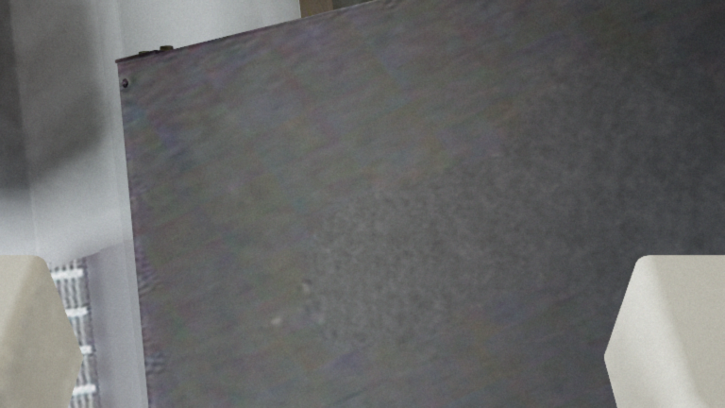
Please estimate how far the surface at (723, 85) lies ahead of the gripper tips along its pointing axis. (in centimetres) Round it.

34 cm

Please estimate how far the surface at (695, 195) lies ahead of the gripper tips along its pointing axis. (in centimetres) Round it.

30 cm

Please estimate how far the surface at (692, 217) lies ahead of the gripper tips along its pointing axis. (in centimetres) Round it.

29 cm

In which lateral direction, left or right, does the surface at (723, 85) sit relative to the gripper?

Right

